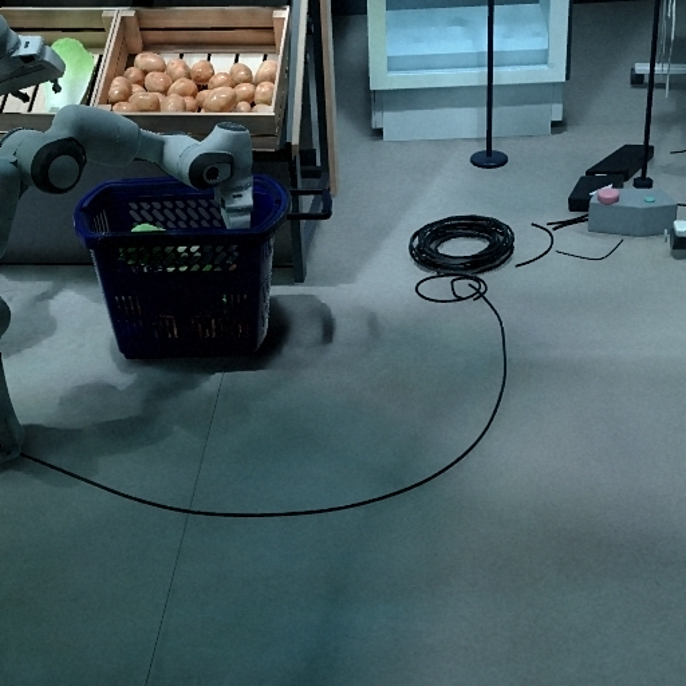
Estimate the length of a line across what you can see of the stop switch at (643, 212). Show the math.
Actual size ≈ 23.3 cm
Opposite edges: (588, 211), (676, 213)
Apparent size = √((676 - 588)² + (213 - 211)²) = 88 px
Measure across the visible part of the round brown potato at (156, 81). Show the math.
Actual size ≈ 7.0 cm
Opposite edges: (144, 79), (170, 85)
Apparent size = √((170 - 144)² + (85 - 79)²) = 27 px
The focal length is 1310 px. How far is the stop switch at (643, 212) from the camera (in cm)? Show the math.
Depth = focal length × actual size / apparent size = 1310 × 23.3 / 88 = 346.9 cm
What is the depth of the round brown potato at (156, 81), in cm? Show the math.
Depth = focal length × actual size / apparent size = 1310 × 7.0 / 27 = 339.6 cm
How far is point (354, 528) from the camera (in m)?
2.497
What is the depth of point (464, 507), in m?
2.539
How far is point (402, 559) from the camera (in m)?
2.412
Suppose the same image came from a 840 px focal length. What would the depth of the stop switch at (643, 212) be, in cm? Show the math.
Depth = focal length × actual size / apparent size = 840 × 23.3 / 88 = 222.4 cm
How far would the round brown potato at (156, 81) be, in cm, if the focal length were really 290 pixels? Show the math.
Depth = focal length × actual size / apparent size = 290 × 7.0 / 27 = 75.2 cm
